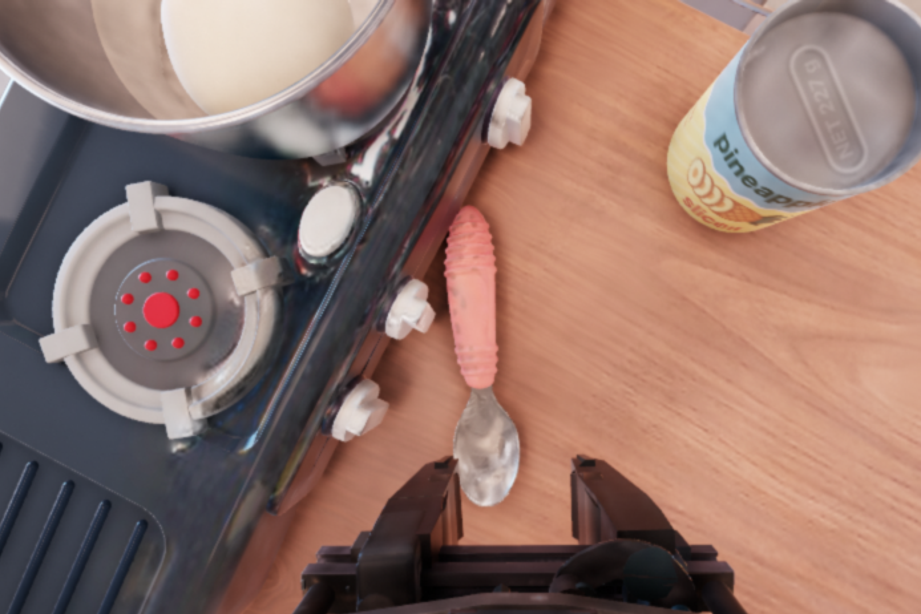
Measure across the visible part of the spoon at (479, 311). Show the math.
True span ~ 13.5 cm
Opposite edges: (474, 206), (489, 506)
Span in the image = sqrt((489 - 474)**2 + (506 - 206)**2) = 300 px
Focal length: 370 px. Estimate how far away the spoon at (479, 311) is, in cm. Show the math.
Depth = focal length * true span / span in the image = 370 * 13.5 / 300 = 16.6 cm
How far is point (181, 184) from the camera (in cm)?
13.9
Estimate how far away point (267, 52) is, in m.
0.095
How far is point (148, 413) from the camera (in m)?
0.133
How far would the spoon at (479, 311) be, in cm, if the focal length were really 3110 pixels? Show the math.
Depth = focal length * true span / span in the image = 3110 * 13.5 / 300 = 139.9 cm
